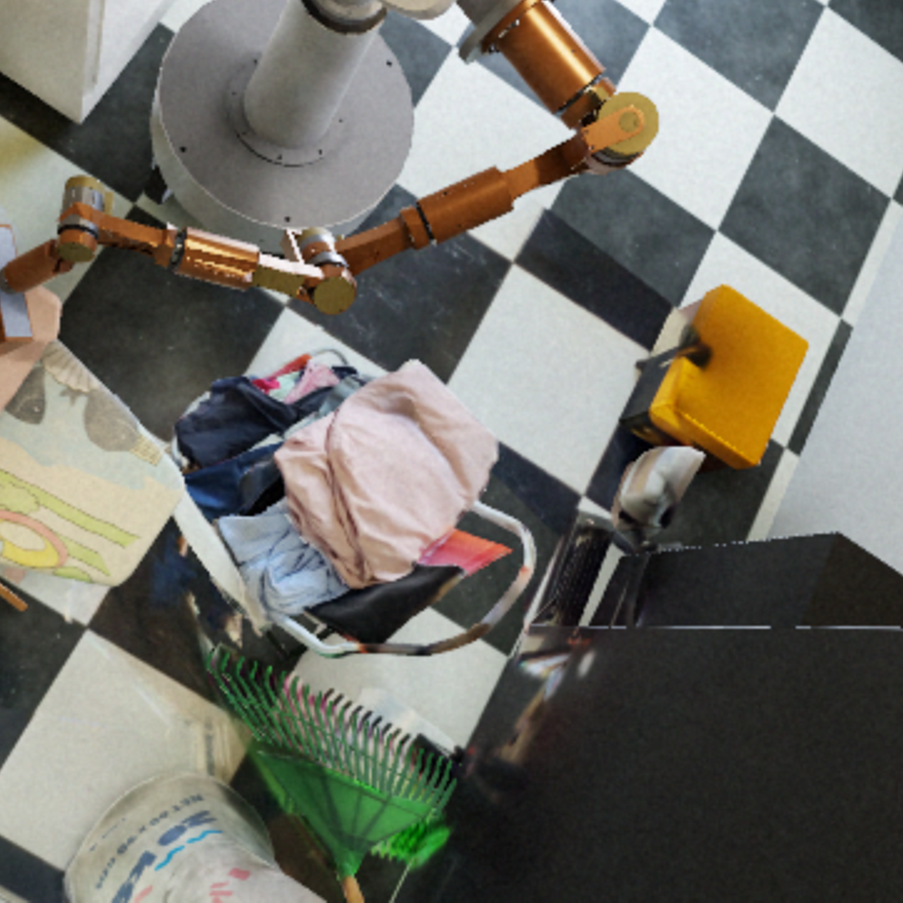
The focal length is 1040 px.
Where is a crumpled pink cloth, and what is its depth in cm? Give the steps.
Location: (387, 432)
Edge pixels: (326, 415), (445, 533)
Span in pixels = √((445 - 326)² + (533 - 415)²) = 168 px
True span ≈ 29.6 cm
Distance from the camera = focal length × true span / span in pixels = 1040 × 29.6 / 168 = 183.2 cm
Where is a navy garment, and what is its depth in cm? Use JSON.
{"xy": [240, 400], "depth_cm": 198.1}
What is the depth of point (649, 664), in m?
1.84
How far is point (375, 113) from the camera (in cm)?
217.6
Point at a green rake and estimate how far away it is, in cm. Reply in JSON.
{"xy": [345, 806], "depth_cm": 185.9}
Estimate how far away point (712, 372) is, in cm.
240.4
